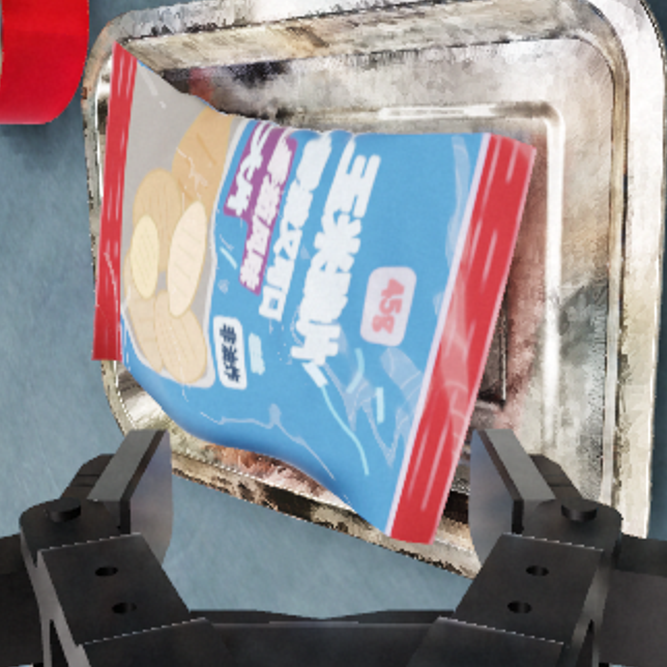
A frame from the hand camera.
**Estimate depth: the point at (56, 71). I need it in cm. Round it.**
43 centimeters

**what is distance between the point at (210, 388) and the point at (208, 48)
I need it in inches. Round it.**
5 inches

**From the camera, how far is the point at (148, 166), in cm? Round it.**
37 centimeters

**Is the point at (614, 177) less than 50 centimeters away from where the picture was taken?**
yes

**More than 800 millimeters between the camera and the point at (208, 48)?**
no

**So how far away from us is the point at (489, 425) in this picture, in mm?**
315 millimeters

